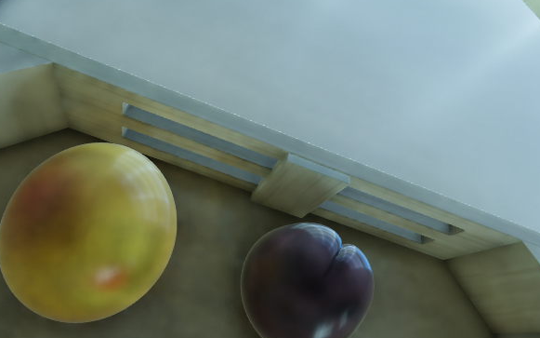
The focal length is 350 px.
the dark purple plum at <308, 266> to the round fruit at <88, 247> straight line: 0.07 m
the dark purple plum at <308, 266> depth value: 0.13 m
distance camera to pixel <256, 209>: 0.19 m
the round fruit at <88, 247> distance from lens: 0.10 m
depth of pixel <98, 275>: 0.10 m
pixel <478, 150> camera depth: 0.29 m
